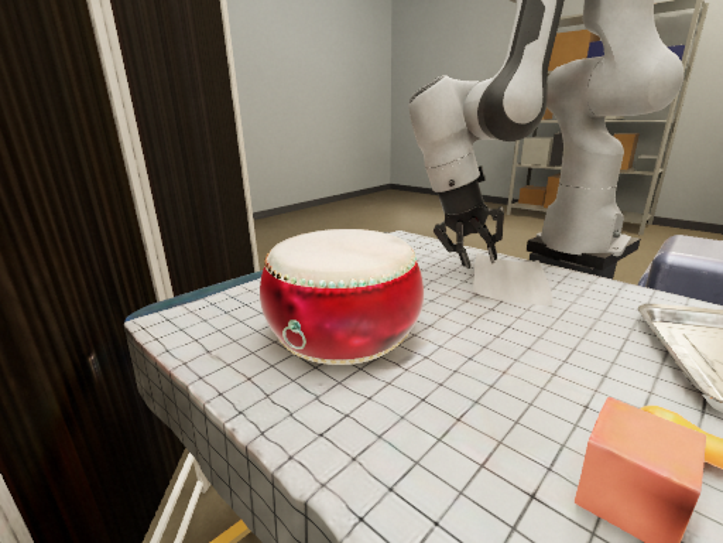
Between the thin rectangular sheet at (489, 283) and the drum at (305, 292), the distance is 16.7 inches.
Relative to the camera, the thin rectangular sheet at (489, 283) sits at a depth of 29.8 inches.
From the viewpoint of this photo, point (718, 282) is 30.4 inches away.
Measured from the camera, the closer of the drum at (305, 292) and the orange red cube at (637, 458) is the orange red cube.
